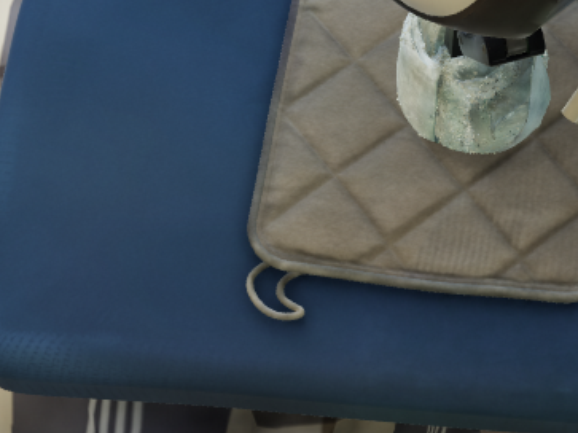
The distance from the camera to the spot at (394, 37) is 32in.
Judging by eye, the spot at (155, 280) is 30in from the camera.
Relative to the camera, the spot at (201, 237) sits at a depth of 30in.
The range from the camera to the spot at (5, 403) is 36in.
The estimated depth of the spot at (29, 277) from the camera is 30in.
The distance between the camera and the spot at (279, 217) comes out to 30in.
